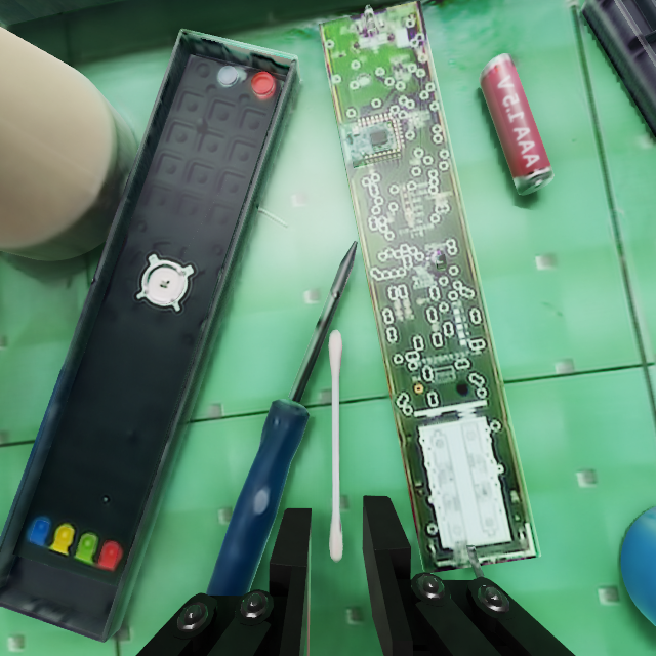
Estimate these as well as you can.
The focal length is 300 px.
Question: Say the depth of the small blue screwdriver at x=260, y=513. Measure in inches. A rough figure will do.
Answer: 4

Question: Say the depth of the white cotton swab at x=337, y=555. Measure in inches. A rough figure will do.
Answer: 4

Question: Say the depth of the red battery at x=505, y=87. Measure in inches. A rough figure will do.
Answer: 4

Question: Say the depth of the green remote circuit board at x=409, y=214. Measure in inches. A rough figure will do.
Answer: 4

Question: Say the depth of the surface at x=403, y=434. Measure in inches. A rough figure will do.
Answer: 4

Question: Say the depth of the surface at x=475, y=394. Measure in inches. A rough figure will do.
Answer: 4

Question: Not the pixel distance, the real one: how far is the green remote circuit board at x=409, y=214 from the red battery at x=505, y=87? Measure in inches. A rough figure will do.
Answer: 2

